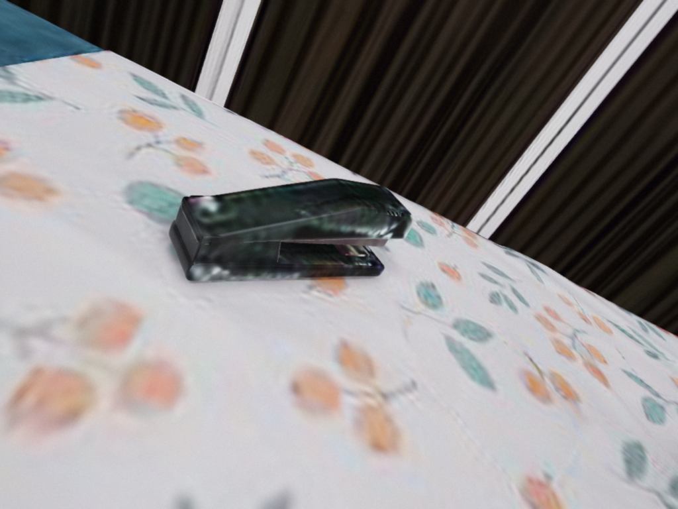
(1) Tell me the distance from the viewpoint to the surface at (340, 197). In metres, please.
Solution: That's 0.193 metres.
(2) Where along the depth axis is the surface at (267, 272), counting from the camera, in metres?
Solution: 0.184 metres, roughly.
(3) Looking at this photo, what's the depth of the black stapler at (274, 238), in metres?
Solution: The camera is 0.173 metres from the black stapler at (274, 238).
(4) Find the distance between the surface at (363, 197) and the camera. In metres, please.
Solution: Around 0.203 metres.
